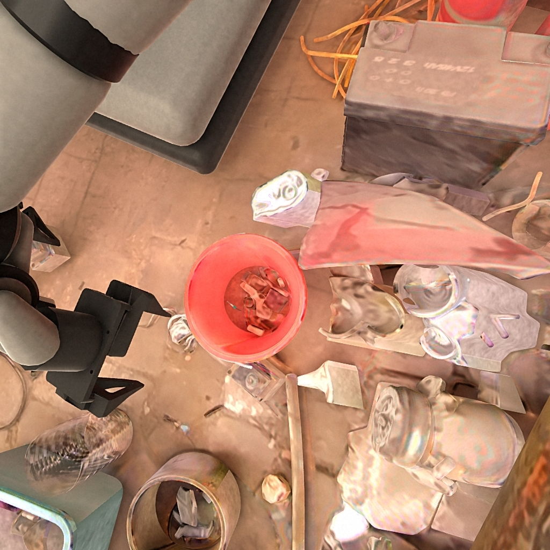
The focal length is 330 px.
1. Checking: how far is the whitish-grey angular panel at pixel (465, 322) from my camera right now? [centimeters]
44.1 cm.
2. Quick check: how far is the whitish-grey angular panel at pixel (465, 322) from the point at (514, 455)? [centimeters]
17.0 cm.
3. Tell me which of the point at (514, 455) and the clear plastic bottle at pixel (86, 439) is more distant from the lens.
The clear plastic bottle at pixel (86, 439).
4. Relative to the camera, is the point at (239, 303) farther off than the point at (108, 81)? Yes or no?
Yes.
